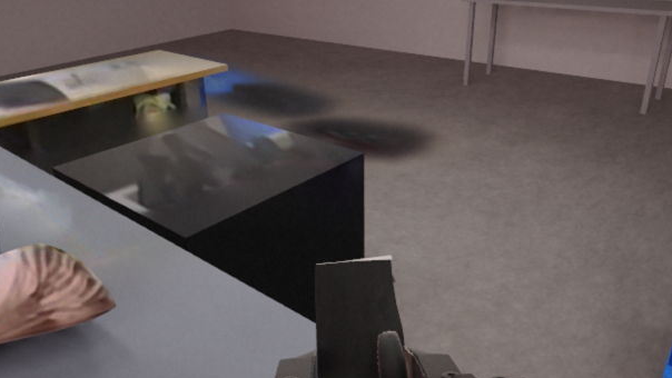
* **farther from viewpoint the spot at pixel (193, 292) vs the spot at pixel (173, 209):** The spot at pixel (173, 209)
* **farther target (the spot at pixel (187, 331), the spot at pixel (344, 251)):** The spot at pixel (344, 251)
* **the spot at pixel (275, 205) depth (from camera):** 5.7 ft
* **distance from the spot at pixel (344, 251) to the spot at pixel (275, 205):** 1.4 ft
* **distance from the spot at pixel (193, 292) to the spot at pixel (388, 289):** 3.1 ft
